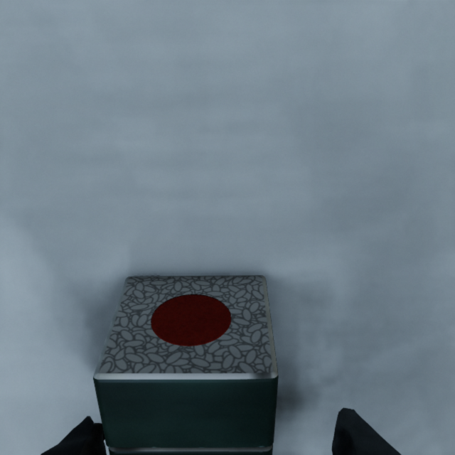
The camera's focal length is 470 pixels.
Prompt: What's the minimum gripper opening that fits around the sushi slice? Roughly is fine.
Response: Approximately 4 centimetres.

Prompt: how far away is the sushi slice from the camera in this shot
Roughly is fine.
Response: Approximately 10 centimetres.

